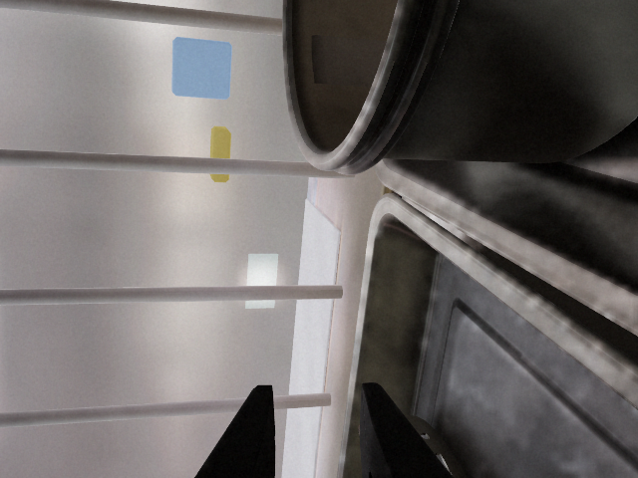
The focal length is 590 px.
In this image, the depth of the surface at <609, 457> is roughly 22 cm.
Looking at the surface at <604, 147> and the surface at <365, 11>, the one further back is the surface at <365, 11>.
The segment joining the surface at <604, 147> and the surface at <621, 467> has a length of 12 cm.
